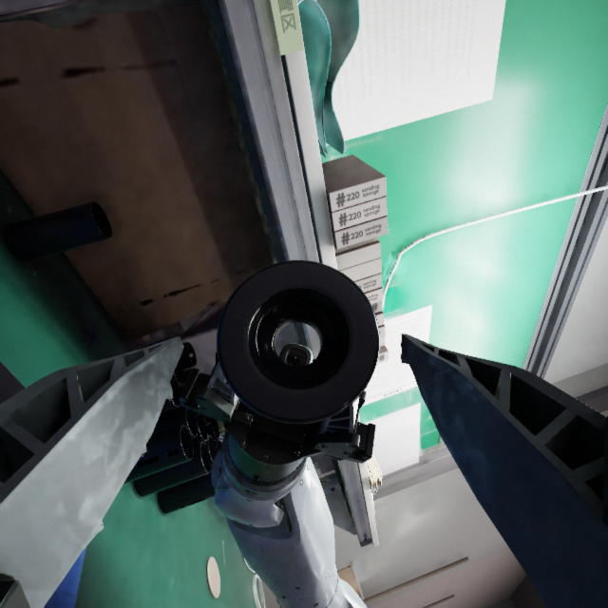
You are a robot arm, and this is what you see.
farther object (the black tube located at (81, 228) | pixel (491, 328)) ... Pixel (491, 328)
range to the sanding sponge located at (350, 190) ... 380 millimeters
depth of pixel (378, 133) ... 569 millimeters
